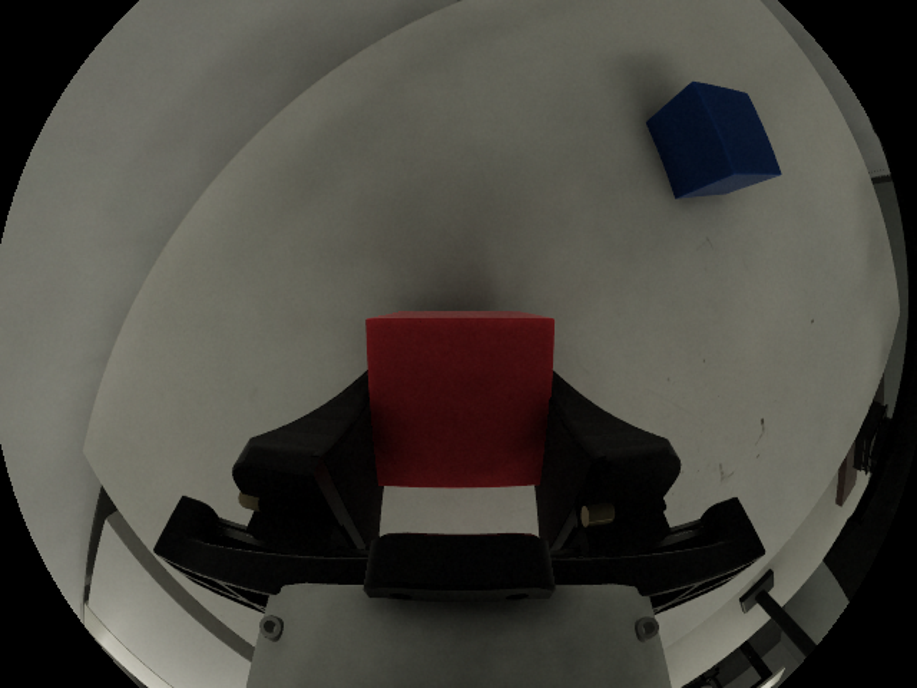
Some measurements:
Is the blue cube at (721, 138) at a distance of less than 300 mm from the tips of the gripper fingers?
Yes

